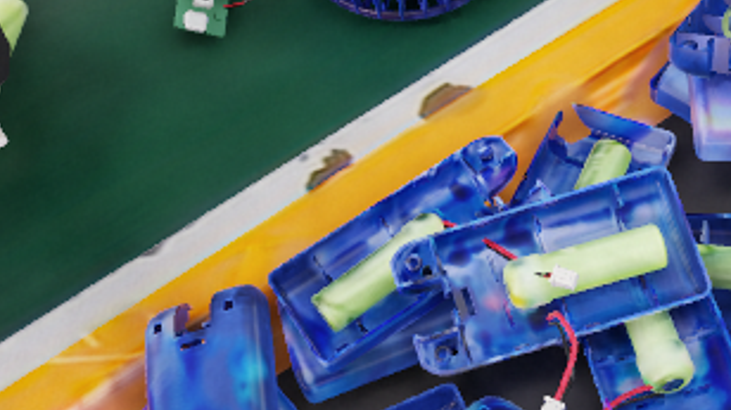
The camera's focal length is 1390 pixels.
- distance between pixel (689, 325) and the loose blue casing @ (634, 361): 2.1 cm.
- distance between pixel (378, 380) and pixel (729, 323): 11.5 cm.
- distance between pixel (212, 86) and pixel (331, 394): 14.0 cm.
- distance between pixel (703, 100) and pixel (167, 389): 19.4 cm.
- the loose blue casing @ (634, 361) distance from viewpoint: 43.3 cm.
- pixel (378, 380) depth: 45.9 cm.
